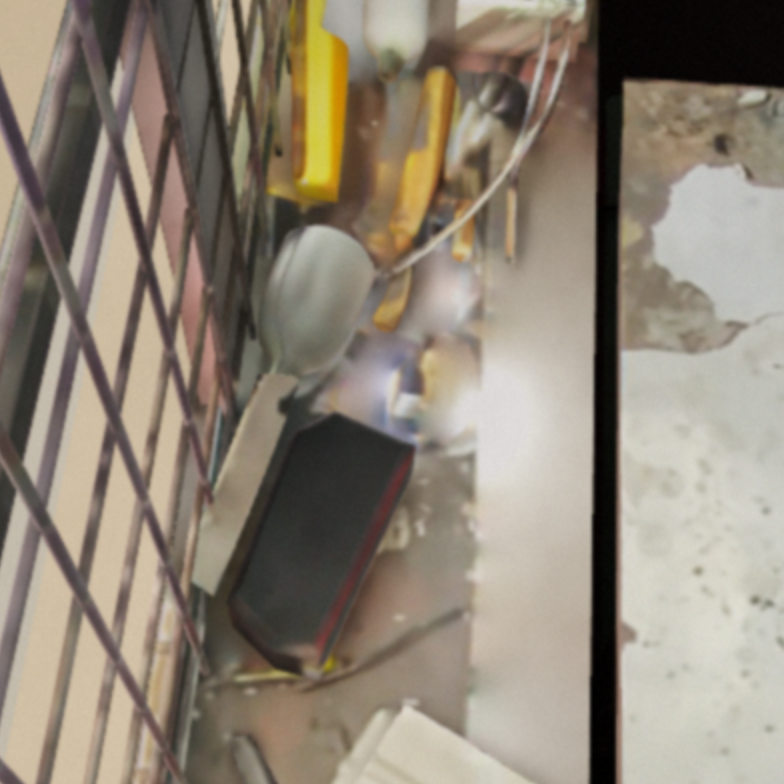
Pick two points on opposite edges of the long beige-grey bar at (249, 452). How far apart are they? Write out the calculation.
Actual size ≈ 9.4 cm
Edges: (198, 586), (280, 374)
Apparent size = sqrt((280 - 198)^2 + (586 - 374)^2) = 227 px
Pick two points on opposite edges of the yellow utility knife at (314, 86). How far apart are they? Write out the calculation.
Actual size ≈ 2.7 cm
Edges: (292, 86), (347, 86)
Apparent size = 347 - 292 = 55 px
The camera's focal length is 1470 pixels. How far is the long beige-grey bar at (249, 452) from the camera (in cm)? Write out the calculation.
Distance = focal length * actual size / apparent size = 1470 * 9.4 / 227 = 60.9 cm
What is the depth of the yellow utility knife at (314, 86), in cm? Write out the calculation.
Distance = focal length * actual size / apparent size = 1470 * 2.7 / 55 = 72.2 cm
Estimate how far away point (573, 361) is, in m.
0.665
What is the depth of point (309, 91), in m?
0.708
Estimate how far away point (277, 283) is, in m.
0.635
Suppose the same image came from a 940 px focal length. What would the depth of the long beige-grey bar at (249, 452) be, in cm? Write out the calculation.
Distance = focal length * actual size / apparent size = 940 * 9.4 / 227 = 38.9 cm
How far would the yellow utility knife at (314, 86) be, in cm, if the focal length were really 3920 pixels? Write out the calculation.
Distance = focal length * actual size / apparent size = 3920 * 2.7 / 55 = 192.4 cm
